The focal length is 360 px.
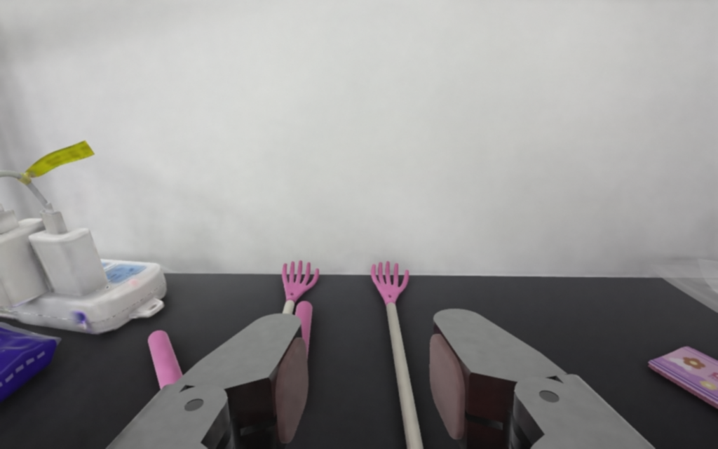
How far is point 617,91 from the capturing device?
0.323m

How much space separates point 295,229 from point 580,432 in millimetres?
352

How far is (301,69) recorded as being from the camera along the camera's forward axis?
356 millimetres

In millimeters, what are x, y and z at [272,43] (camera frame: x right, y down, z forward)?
(-84, -177, 351)

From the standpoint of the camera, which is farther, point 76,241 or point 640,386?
point 76,241

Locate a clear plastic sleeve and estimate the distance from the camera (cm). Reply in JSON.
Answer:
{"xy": [688, 274], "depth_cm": 34.6}

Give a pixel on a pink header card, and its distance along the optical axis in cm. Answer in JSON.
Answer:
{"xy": [695, 372], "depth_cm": 22.6}

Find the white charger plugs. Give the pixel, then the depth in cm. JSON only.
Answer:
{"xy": [67, 269], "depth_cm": 28.1}

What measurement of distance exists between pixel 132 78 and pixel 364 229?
0.965 ft

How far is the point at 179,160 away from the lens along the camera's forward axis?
40.5 cm

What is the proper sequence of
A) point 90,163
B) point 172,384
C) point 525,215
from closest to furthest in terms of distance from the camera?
point 172,384
point 525,215
point 90,163

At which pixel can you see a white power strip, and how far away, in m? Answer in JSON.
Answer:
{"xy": [118, 306], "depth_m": 0.299}

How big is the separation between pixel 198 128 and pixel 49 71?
0.176 m

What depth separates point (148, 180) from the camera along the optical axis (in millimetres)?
419

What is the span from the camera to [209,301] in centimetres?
34.1

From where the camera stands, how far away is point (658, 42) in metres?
0.307

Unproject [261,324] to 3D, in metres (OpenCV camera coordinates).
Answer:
(-0.040, 0.041, 0.149)

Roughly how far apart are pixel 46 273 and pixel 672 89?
21.66 inches

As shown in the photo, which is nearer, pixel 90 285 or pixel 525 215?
pixel 90 285

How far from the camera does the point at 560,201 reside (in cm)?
36.1

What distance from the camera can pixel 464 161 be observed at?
1.186 feet

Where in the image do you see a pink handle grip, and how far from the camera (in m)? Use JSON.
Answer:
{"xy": [169, 368], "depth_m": 0.233}
